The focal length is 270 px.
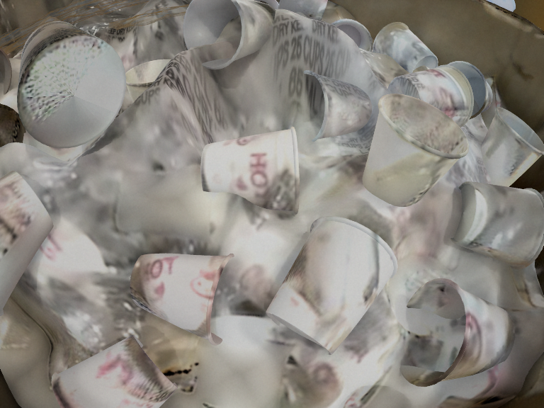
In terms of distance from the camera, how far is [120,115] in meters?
0.131

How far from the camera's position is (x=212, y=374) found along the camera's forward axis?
0.127 metres

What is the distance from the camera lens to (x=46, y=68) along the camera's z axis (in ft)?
0.237

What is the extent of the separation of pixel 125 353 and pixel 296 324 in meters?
0.086

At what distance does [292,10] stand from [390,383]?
365 mm

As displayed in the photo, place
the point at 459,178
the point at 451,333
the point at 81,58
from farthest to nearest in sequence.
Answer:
the point at 459,178 → the point at 451,333 → the point at 81,58

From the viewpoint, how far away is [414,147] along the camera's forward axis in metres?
0.107

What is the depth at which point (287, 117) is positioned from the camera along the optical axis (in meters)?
0.194

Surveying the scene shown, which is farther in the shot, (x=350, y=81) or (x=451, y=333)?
(x=350, y=81)

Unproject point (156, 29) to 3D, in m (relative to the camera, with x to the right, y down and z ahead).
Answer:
(-0.129, -0.196, 0.236)

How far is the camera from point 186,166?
15.7 centimetres

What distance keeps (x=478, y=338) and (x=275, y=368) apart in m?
0.107

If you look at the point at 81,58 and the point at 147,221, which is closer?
the point at 81,58

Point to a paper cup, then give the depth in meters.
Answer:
(163, 288), 0.127 meters

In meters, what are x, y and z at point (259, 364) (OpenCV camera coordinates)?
(-0.007, 0.091, 0.133)

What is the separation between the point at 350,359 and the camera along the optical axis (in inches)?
4.39

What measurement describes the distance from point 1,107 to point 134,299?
16.0 cm

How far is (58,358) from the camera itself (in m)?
0.114
